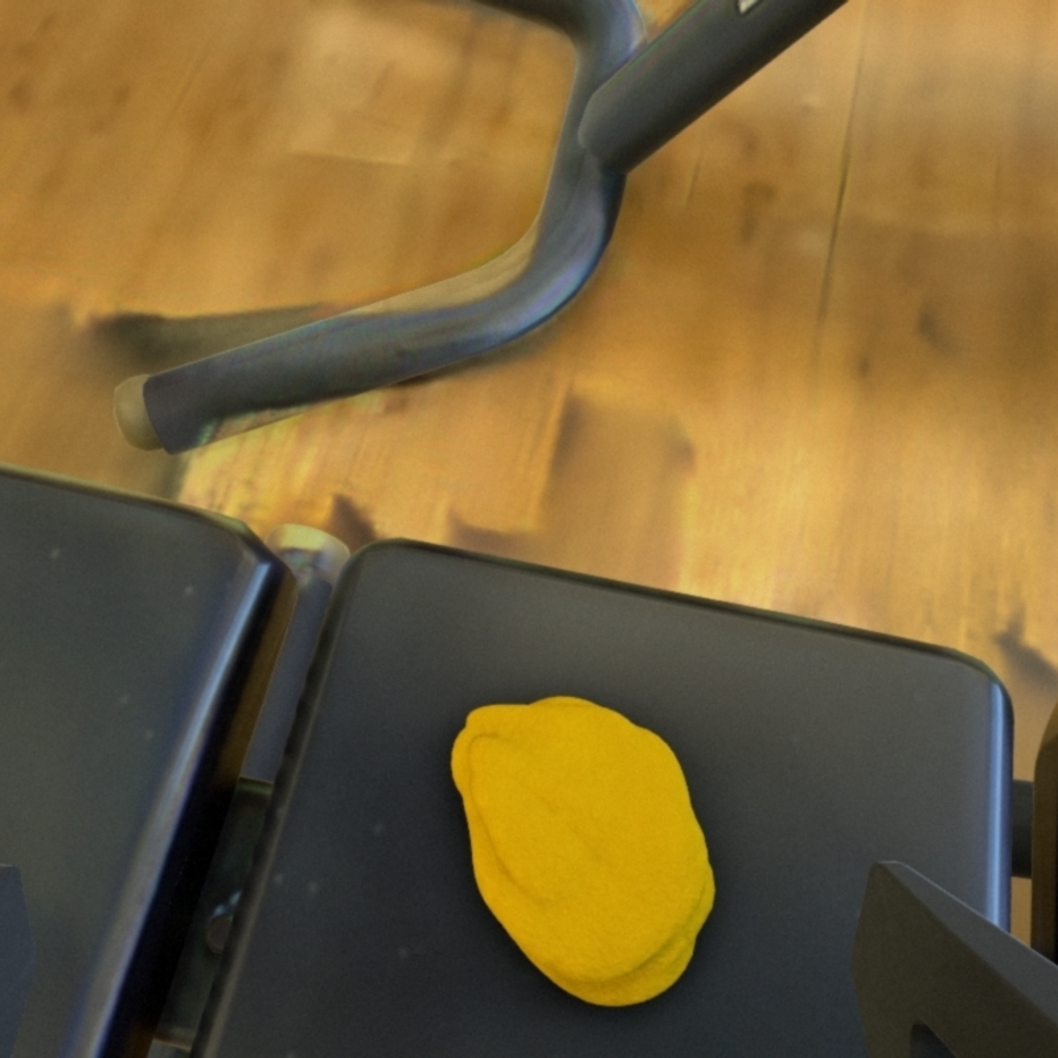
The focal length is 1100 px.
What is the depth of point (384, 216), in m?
1.03
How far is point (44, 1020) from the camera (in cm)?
29.9
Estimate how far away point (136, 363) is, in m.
0.98
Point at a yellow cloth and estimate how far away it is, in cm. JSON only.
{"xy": [573, 783], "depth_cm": 29.6}
